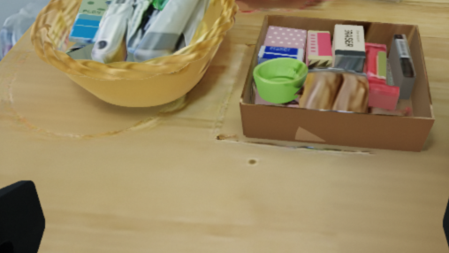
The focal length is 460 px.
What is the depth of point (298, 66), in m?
0.37
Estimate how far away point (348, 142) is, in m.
0.35
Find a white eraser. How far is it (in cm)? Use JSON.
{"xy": [346, 42], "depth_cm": 39.6}
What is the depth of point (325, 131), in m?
0.34
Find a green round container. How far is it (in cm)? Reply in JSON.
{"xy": [288, 71], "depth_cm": 38.1}
